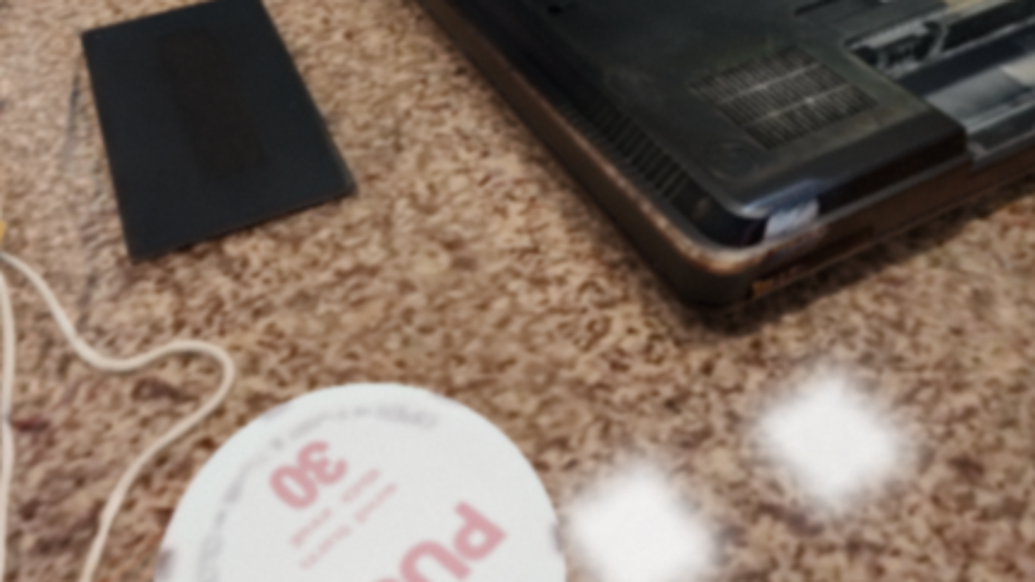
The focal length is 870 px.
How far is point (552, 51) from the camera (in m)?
0.31
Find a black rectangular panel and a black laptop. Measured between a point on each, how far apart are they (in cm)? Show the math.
Black rectangular panel: pixel (168, 118), depth ≈ 33.6 cm
Black laptop: pixel (791, 46), depth ≈ 29.7 cm
Offset across the image ≈ 22.5 cm
Depth offset = 33.6 − 29.7 = 3.9 cm
Straight-line distance = √(offset across the image² + depth offset²) = √(22.5² + 3.9²) = 22.8 cm
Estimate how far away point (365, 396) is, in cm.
13.6
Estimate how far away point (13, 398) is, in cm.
25.5
